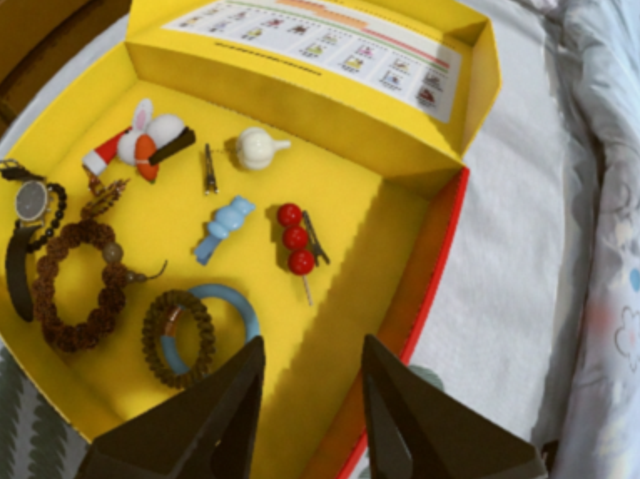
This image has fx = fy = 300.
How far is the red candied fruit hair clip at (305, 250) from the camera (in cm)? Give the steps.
True span ≈ 2.5 cm
Edges: (287, 259), (320, 243)
Span in pixels = √((320 − 287)² + (259 − 243)²) = 37 px
Distance from the camera = focal length × true span ÷ span in pixels = 300 × 2.5 ÷ 37 = 20.3 cm
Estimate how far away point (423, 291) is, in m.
0.147
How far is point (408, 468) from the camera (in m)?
0.070
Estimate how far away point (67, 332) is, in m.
0.150
